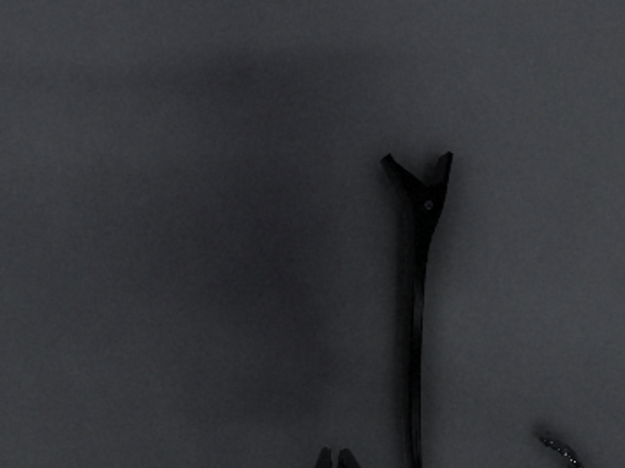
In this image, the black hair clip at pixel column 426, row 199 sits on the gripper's right.
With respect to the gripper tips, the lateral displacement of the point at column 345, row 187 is 0.006 meters right.
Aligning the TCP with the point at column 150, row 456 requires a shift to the left.
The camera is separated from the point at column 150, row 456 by 0.114 meters.
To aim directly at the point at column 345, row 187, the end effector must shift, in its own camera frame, up.
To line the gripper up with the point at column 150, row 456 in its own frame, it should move 0.059 meters left and 0.026 meters down.
